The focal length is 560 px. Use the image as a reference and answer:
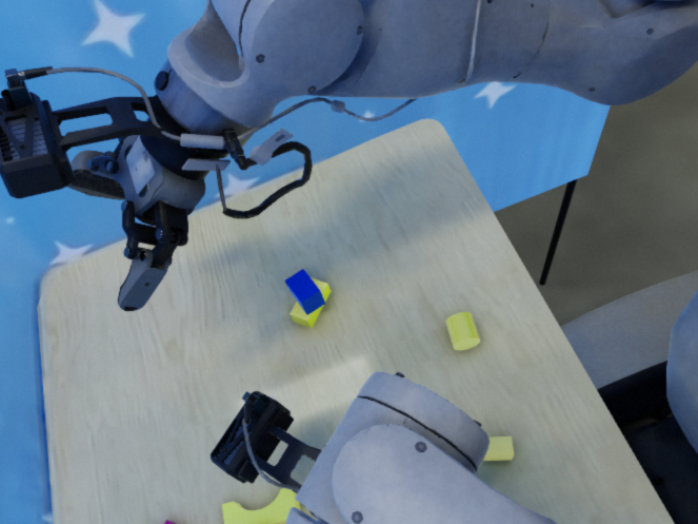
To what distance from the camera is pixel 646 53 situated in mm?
459

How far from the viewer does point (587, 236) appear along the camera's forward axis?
4.879 feet

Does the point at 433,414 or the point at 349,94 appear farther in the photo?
the point at 349,94

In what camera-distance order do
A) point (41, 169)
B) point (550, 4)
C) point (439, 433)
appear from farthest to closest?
point (550, 4) > point (41, 169) > point (439, 433)

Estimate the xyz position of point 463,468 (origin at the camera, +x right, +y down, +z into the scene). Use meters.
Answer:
(0.051, 0.093, 0.248)

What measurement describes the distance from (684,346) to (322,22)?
362mm

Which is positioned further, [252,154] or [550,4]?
[550,4]

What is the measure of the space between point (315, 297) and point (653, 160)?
4.330 ft

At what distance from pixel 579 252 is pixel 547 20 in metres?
1.14

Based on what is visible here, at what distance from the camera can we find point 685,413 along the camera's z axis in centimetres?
49.6

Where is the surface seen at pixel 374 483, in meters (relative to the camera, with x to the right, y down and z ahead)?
(0.011, 0.099, 0.245)

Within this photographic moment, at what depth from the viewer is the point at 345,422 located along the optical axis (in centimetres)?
29.4

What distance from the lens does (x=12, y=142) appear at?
321 mm

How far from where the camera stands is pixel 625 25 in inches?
17.55

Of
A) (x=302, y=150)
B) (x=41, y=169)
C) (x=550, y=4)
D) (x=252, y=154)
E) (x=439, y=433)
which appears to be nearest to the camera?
(x=439, y=433)

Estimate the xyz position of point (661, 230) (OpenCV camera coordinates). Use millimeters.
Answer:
(786, -76, 1464)

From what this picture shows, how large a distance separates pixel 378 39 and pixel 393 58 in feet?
0.05

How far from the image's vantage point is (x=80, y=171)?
45.2 centimetres

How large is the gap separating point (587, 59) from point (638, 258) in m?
1.12

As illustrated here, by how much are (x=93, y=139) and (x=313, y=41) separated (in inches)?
5.80

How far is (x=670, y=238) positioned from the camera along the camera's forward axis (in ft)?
4.75

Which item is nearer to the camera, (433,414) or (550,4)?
(433,414)

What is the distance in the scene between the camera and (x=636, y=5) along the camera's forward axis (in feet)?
1.49
